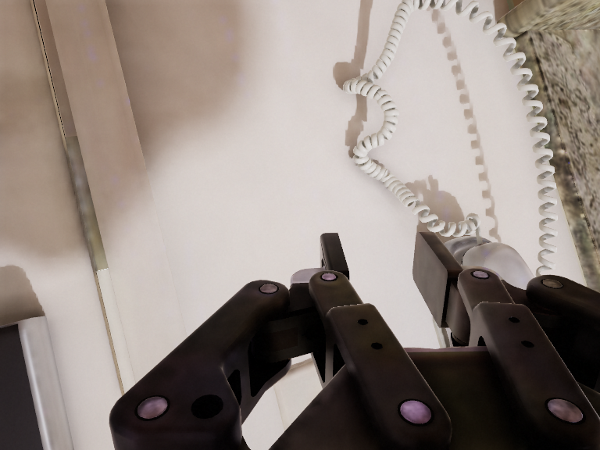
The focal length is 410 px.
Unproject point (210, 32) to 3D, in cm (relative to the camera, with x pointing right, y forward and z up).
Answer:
(-6.9, 31.9, 14.9)

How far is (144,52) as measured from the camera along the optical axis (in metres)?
0.296

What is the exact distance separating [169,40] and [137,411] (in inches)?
11.58

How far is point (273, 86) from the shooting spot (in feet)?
1.094

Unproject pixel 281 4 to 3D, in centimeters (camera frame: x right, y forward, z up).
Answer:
(-1.6, 34.9, 18.7)

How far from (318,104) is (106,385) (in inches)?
10.22

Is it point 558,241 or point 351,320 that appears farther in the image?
point 558,241

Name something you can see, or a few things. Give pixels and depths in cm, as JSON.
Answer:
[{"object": "white coiled telephone cable", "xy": [365, 163], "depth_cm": 35.1}]

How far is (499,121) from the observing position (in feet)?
1.420

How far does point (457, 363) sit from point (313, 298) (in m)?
0.042

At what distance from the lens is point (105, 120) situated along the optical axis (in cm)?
27.0

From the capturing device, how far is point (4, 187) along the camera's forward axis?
0.252 m

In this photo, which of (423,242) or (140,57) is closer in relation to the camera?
(423,242)

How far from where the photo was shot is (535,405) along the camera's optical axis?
0.071 meters

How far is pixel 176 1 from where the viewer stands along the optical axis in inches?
12.29

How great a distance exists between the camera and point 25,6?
273 mm

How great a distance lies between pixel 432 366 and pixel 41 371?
0.720 feet
